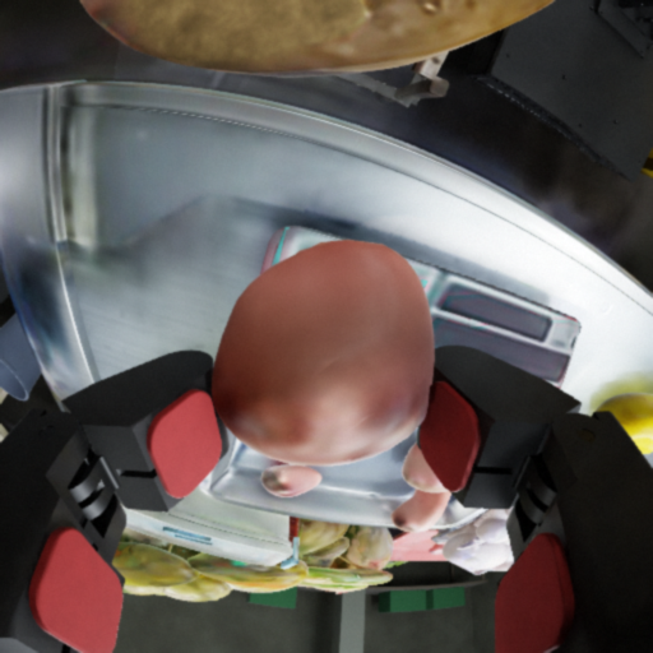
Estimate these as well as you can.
what depth is the point at <8, 385> at Around 1102 mm
what depth is the point at <281, 288> at Around 102 mm
what depth is the point at <73, 399> at Around 85 mm
